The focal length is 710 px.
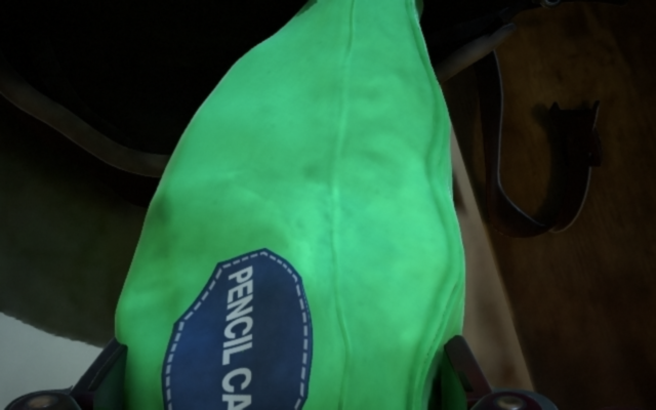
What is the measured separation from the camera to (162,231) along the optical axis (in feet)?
0.581

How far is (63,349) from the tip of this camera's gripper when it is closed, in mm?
107

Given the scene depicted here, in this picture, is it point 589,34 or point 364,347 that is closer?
point 364,347

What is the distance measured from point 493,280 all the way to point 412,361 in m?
0.309

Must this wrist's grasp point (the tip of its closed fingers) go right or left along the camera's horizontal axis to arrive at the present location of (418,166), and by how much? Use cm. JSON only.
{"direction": "right", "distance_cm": 3.4}

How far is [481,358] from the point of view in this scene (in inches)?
16.49

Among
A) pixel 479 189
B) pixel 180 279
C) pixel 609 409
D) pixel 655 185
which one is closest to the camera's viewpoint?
pixel 609 409

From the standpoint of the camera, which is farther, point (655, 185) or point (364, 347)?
point (655, 185)

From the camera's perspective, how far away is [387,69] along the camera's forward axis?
20.6 centimetres

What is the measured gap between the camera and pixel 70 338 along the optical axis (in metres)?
0.255

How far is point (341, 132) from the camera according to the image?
0.187 meters

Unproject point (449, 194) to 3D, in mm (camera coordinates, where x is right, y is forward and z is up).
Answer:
(33, 192, 3)

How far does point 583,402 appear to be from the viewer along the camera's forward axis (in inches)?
15.04

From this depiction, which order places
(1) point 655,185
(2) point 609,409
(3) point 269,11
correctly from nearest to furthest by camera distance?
(2) point 609,409 → (3) point 269,11 → (1) point 655,185

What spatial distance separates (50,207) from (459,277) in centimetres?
16.4

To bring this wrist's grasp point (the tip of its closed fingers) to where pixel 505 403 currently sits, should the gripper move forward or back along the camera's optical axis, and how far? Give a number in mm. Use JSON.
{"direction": "back", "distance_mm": 55}

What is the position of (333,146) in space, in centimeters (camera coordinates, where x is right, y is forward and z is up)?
(0.1, 18.5, 1.5)

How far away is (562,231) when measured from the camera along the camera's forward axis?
1.239ft

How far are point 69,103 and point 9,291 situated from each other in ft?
0.239

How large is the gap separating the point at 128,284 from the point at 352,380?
66 mm

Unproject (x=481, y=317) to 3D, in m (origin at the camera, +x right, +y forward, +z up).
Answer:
(0.093, 0.432, -0.068)

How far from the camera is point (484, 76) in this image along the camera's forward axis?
1.172 feet

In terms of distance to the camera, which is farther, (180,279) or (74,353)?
(74,353)

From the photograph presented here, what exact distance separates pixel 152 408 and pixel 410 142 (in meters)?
0.095

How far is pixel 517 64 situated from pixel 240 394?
30.4 centimetres

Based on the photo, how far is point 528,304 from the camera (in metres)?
0.401

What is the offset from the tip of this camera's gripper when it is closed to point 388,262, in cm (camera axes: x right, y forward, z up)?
(2.4, -2.0, 2.7)
